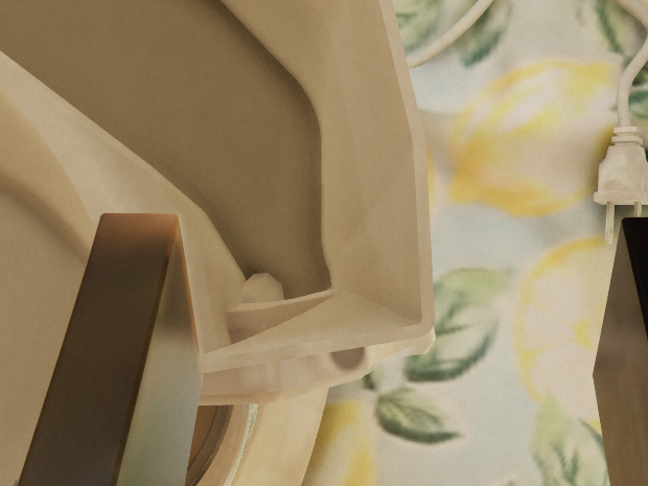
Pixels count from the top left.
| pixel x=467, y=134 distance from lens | 0.47 meters |
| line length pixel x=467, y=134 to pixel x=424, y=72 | 0.03 meters |
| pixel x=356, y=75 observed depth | 0.22 meters |
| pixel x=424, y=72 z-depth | 0.47 meters |
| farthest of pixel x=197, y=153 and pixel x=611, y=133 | pixel x=611, y=133 |
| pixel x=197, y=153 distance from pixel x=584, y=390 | 0.20 meters |
